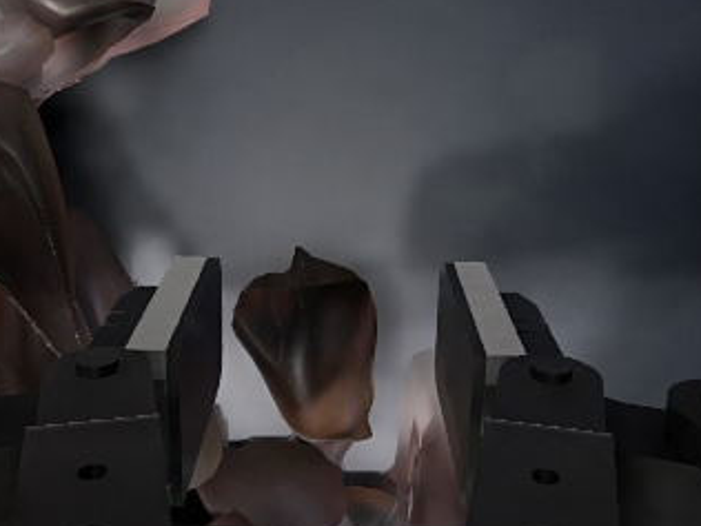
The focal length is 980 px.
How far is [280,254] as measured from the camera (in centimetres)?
18.8

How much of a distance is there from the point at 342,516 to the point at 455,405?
6.2 cm

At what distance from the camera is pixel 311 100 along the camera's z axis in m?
0.182

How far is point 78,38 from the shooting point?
173 millimetres

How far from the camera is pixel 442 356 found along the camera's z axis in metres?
0.153

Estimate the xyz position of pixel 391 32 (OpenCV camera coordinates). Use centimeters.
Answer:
(0.8, -4.3, 17.9)

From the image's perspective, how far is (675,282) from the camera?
189 mm

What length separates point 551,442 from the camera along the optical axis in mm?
91

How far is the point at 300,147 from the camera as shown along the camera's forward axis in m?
0.183

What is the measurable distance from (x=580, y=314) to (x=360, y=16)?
71mm

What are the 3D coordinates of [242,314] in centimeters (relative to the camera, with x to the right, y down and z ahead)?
(-2.0, 0.9, 18.1)

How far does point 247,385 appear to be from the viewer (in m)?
0.193

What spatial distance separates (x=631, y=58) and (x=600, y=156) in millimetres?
19

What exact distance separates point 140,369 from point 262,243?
0.247 feet

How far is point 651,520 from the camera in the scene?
110mm

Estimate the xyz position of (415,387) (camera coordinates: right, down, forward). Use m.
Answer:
(0.013, 0.024, 0.193)
